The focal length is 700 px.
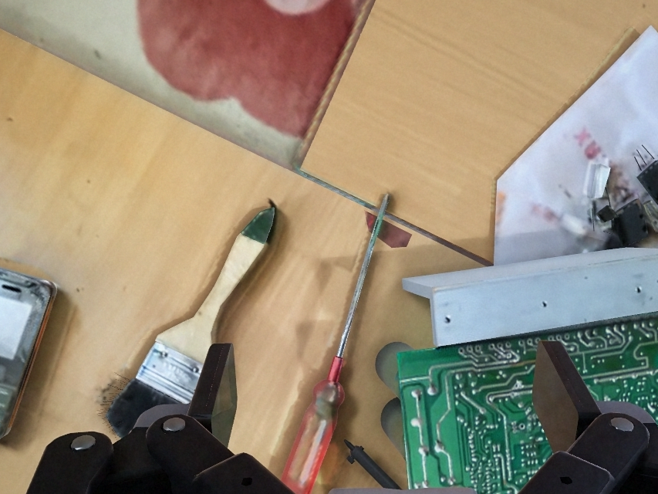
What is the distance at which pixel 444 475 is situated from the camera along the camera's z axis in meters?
0.48

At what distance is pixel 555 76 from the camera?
22.44 inches

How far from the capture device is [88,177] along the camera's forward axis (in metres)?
0.52

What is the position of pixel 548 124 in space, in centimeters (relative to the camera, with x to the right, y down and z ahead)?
(17.9, -10.0, 56.8)

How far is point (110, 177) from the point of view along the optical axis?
0.52 m

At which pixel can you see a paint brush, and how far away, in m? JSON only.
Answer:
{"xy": [173, 355], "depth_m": 0.511}

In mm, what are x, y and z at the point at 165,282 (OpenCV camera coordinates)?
(-123, 27, 526)

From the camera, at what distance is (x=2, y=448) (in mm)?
506

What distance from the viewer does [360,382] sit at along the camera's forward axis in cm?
54.0

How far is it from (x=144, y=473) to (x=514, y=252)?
0.45 metres

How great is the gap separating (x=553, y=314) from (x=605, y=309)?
0.126 feet

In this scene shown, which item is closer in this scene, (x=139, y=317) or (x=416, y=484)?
(x=416, y=484)

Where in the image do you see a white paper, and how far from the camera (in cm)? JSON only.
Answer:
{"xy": [656, 114], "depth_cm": 57.4}

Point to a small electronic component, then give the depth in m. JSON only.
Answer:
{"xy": [650, 211], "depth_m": 0.567}

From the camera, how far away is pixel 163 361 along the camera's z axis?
1.673 feet

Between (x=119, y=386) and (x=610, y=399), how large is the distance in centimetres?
35.6

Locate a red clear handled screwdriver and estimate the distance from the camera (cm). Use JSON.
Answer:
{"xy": [325, 414], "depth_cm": 51.6}

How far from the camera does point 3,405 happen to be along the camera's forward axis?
49.3cm

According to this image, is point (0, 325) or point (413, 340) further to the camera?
point (413, 340)

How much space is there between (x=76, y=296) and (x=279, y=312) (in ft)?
0.49

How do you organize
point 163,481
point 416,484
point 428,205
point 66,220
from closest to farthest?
point 163,481 → point 416,484 → point 66,220 → point 428,205
